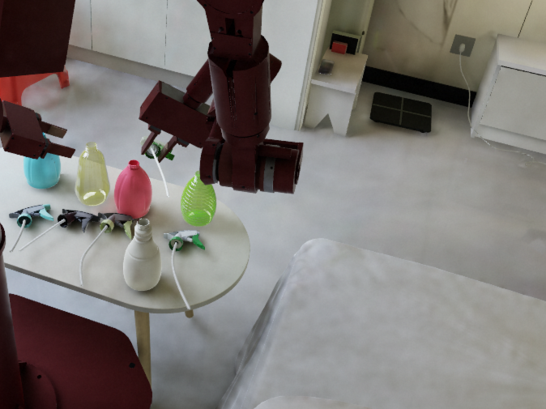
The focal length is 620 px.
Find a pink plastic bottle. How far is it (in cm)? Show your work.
Pixel: (128, 185)
Endpoints: (133, 159), (133, 218)
Size in the image = 218 − 159 = 59 px
Actual size ≈ 14.2 cm
Distance = focal length × actual size ÷ size in the image = 620 × 14.2 ÷ 59 = 149.2 cm
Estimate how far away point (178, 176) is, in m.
2.28
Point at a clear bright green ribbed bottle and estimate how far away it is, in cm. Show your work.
Pixel: (199, 206)
Endpoints: (180, 198), (216, 198)
Size in the image = 216 − 180 = 36 px
Actual size ≈ 8.3 cm
Distance = focal length × actual size ÷ size in the image = 620 × 8.3 ÷ 36 = 142.9 cm
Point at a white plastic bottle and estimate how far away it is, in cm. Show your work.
Pixel: (141, 279)
Endpoints: (124, 254), (160, 254)
Size in the image = 160 − 124 = 36 px
Actual size ≈ 7.2 cm
Distance = focal length × actual size ÷ size in the image = 620 × 7.2 ÷ 36 = 124.0 cm
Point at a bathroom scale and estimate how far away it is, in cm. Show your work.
Pixel: (399, 111)
Endpoints: (371, 105), (431, 119)
Size in the image = √((431 − 371)² + (119 − 105)²) = 62 px
Actual size ≈ 26.7 cm
Distance = focal length × actual size ÷ size in the image = 620 × 26.7 ÷ 62 = 267.0 cm
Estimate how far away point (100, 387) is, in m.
1.28
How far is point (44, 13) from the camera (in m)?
0.77
